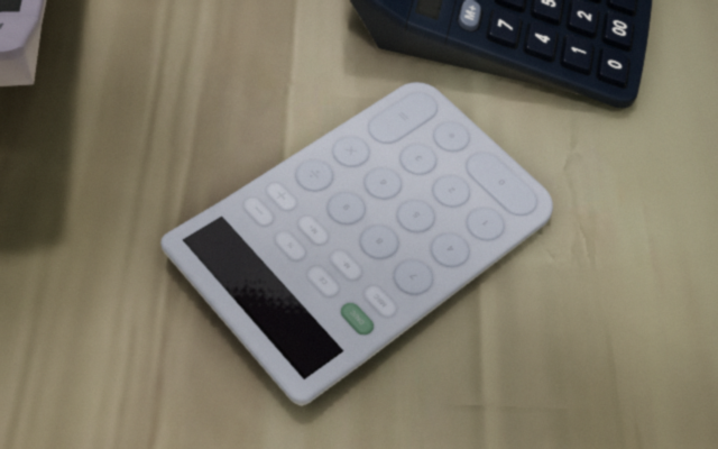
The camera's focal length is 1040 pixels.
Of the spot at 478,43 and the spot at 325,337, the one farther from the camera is the spot at 478,43.
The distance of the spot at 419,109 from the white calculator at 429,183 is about 37 mm.
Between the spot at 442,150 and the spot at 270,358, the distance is 118 mm.
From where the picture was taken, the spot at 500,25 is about 446 mm away.
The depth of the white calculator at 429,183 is 423 mm.
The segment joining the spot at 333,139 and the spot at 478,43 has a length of 75 mm.
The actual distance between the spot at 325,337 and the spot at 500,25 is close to 160 mm.
